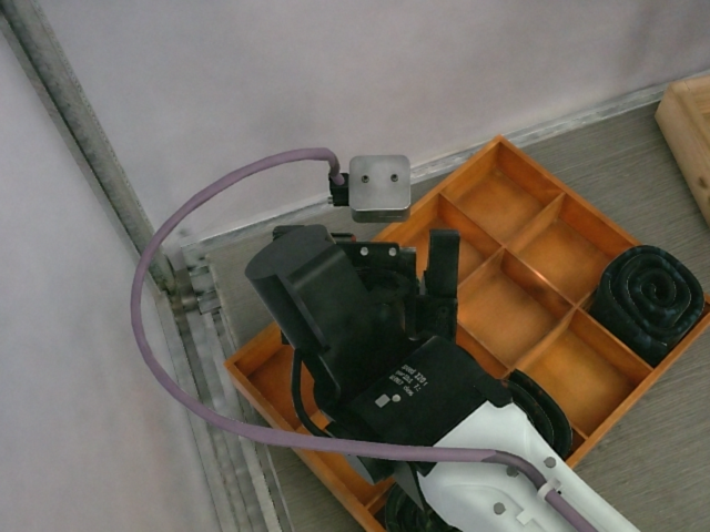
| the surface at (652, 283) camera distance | 70 cm |
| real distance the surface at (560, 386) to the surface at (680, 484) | 12 cm |
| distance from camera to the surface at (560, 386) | 72 cm |
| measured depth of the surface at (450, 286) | 61 cm |
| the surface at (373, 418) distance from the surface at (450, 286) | 20 cm |
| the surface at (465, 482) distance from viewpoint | 39 cm |
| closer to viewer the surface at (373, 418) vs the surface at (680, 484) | the surface at (373, 418) |
